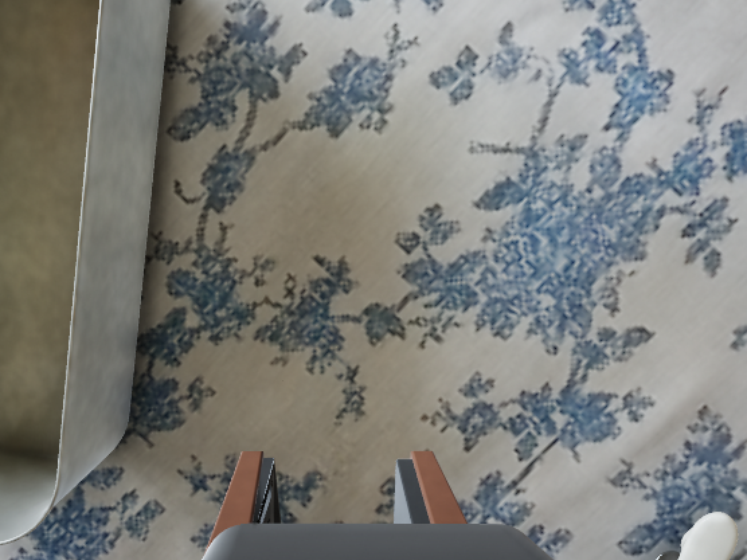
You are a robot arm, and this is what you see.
**Estimate the left/right move needed to align the gripper with the point at (512, 509). (in mm) Positive means left.**
-73

**You're trying to reach the white spoon located at (719, 543). Move left or right?**
right

**Does the TCP fall short of the white spoon located at (719, 543) after 90 mm along its heading?**
No.

**you're the gripper. is the point at (253, 387) less than 74 mm from your fingertips?**
No.

**Work out whether, in its camera frame, the gripper shifts up or down to point straight at the white spoon located at (719, 543).**
down

